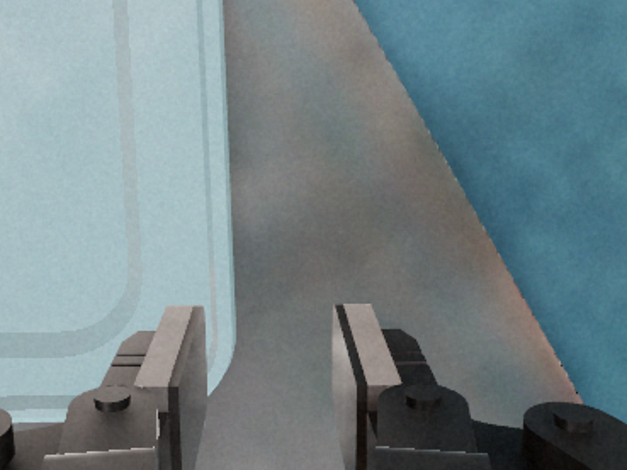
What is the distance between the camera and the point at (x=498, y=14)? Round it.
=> 0.18 m
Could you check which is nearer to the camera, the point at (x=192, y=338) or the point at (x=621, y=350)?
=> the point at (x=192, y=338)
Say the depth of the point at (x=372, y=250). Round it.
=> 0.19 m
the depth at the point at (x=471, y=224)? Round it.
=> 0.19 m
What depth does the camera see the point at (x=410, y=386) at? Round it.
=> 0.11 m
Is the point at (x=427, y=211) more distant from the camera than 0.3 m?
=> nope
